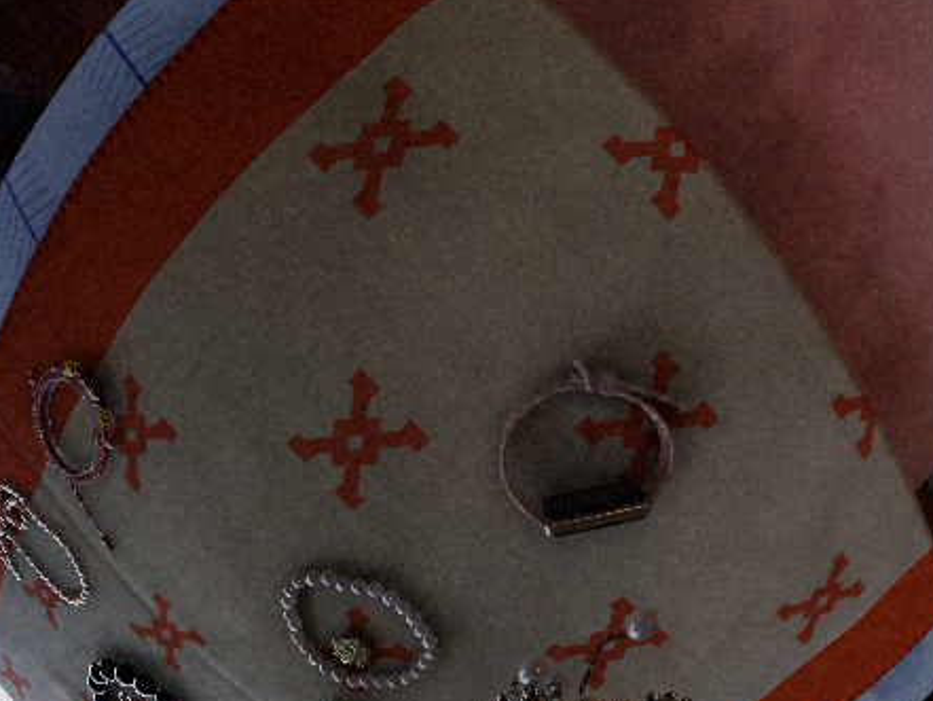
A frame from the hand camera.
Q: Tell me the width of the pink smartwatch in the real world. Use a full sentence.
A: The real width of the pink smartwatch is roughly 65 mm.
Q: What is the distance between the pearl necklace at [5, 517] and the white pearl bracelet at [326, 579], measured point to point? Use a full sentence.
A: distance from the pearl necklace at [5, 517] to the white pearl bracelet at [326, 579] is roughly 241 mm
